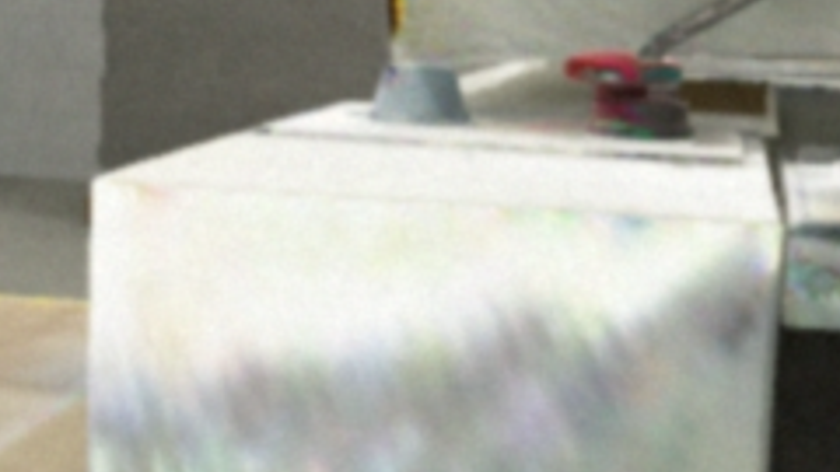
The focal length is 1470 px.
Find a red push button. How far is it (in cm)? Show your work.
Position in the image: (607, 64)
Edge pixels: (563, 73), (681, 73)
Size in pixels = 681 - 563 = 118 px
True size ~ 3.6 cm
Depth = focal length * true size / size in pixels = 1470 * 3.6 / 118 = 44.8 cm
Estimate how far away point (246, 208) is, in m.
0.314
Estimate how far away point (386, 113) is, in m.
0.448
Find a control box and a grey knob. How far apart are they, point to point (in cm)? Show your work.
Control box: pixel (267, 305), depth ~ 31.6 cm
Grey knob: pixel (418, 106), depth ~ 44.7 cm
Gap in the image plane ~ 4.7 cm
Depth gap = 44.7 - 31.6 = 13.1 cm
Total distance = sqrt(gap in the image plane**2 + depth gap**2) = sqrt(4.7**2 + 13.1**2) = 13.9 cm
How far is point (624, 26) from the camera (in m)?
0.507
